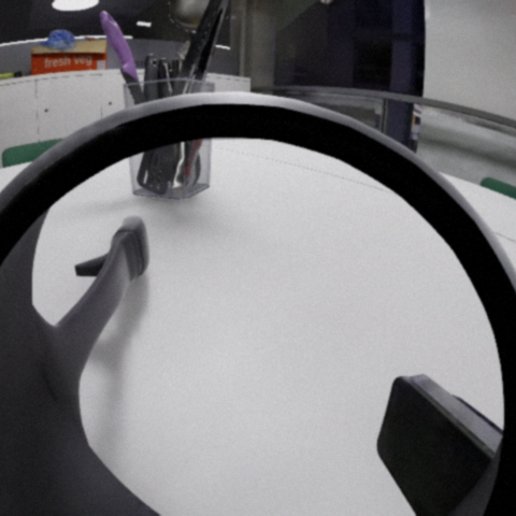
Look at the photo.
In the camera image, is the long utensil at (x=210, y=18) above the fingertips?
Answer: yes
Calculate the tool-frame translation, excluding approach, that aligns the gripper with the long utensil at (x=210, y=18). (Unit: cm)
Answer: 1.3 centimeters to the left, 30.5 centimeters up
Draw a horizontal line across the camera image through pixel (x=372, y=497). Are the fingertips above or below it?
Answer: above
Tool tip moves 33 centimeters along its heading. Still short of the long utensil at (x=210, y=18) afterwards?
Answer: no
